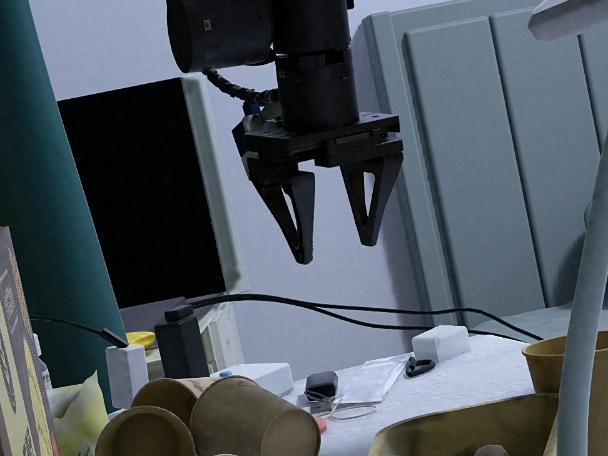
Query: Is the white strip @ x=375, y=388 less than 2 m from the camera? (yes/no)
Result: Yes.
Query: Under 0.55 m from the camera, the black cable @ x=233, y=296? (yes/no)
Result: No.
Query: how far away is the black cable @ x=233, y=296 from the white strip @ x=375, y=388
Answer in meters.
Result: 0.19
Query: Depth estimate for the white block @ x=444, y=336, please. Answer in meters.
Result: 1.21
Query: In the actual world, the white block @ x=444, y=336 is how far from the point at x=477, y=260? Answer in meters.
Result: 1.73
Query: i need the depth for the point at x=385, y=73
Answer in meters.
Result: 2.84
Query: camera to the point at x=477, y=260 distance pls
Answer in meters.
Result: 2.92
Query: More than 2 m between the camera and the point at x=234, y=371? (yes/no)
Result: No.
